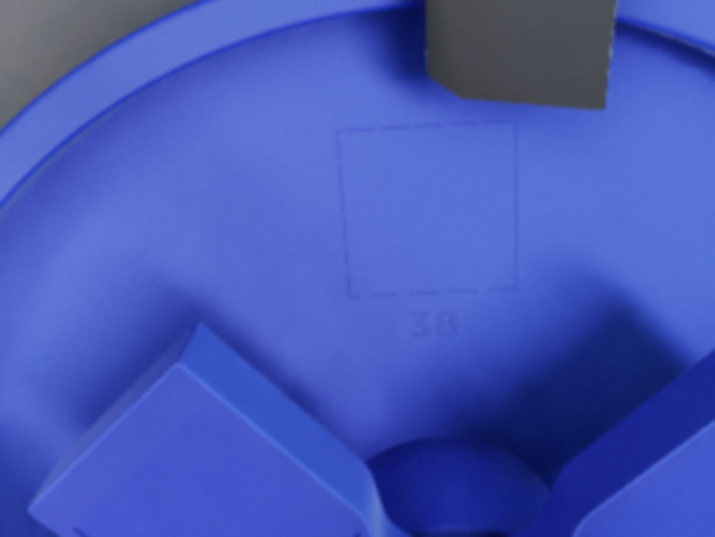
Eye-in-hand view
- Of the two, the surface at <258, 447> and the surface at <123, 368>, which one is farther back? Reply in plain English.
- The surface at <123, 368>, I'd say.
- What is the depth value of the surface at <76, 299>? Round it. Reply in plain English.
- Approximately 14 centimetres.
- Find the distance between the surface at <65, 516> and the surface at <110, 121>. Round it. Reply in plain English.
- I get 6 centimetres.
- What's the distance to the surface at <110, 121> from the camera position? Round it. Reply in plain English.
- Depth: 13 centimetres.
- Please tell me the depth of the surface at <99, 282> as seen from the camera. Round it. Reply in plain English.
- It's 14 centimetres away.
